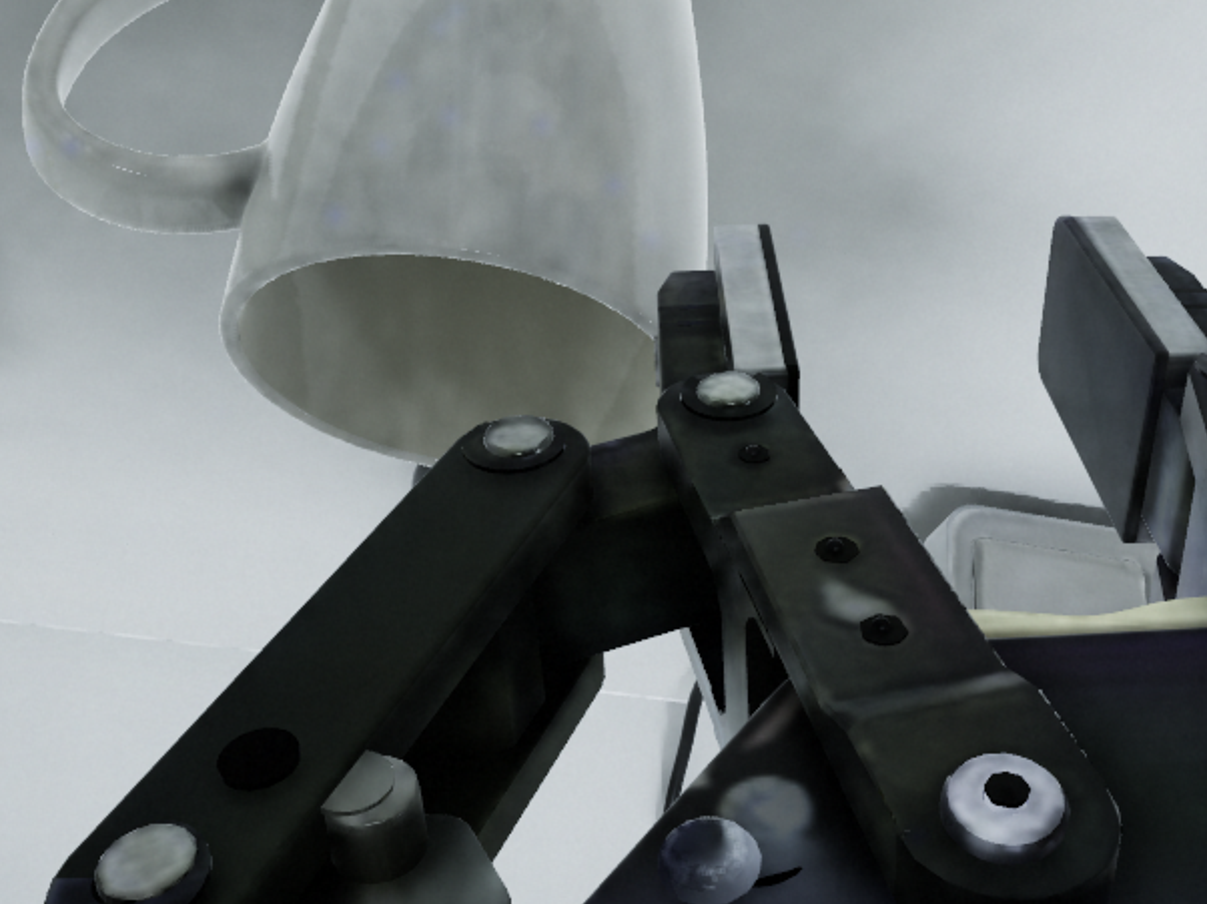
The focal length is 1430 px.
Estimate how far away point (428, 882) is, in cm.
8.8
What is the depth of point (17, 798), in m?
0.65
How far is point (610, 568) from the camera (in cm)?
12.3
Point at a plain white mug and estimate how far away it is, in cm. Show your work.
Position in the image: (540, 11)
Endpoints: (75, 206), (703, 122)
Apparent span = √((703 − 75)² + (206 − 122)²) = 634 px
Actual span ≈ 9.2 cm
Distance = focal length × actual span ÷ apparent span = 1430 × 9.2 ÷ 634 = 20.8 cm
